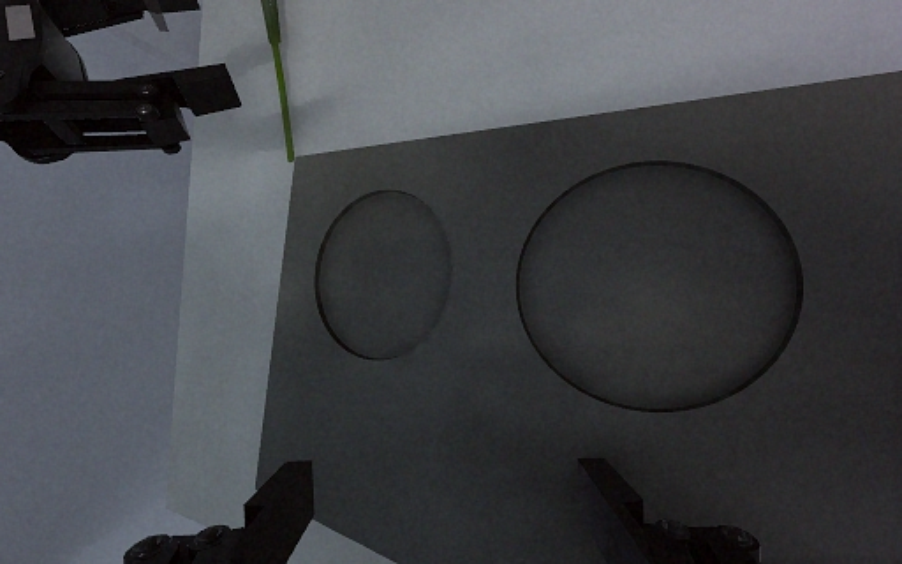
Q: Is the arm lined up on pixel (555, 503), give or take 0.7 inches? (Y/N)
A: N
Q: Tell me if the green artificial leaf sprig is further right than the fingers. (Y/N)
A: N
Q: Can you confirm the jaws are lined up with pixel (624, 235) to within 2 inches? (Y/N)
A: N
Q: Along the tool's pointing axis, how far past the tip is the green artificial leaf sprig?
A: 7 inches
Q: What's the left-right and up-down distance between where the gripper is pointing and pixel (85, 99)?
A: Left: 5 inches; up: 5 inches
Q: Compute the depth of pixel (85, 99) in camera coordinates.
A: 5 inches
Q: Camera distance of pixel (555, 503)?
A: 5 inches
